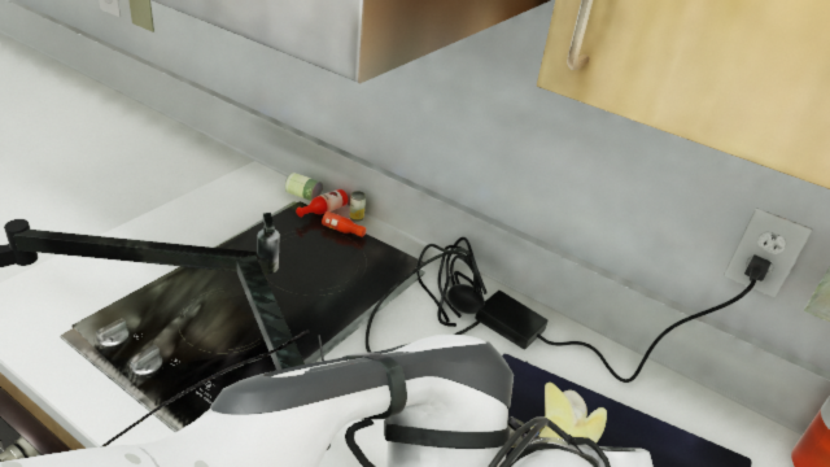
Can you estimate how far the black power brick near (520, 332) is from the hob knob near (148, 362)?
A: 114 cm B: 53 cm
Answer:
B
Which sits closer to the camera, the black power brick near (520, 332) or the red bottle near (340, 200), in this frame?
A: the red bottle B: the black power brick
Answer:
B
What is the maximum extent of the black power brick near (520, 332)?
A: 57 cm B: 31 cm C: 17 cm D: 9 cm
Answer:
D
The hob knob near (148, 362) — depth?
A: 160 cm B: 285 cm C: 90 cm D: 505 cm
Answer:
C
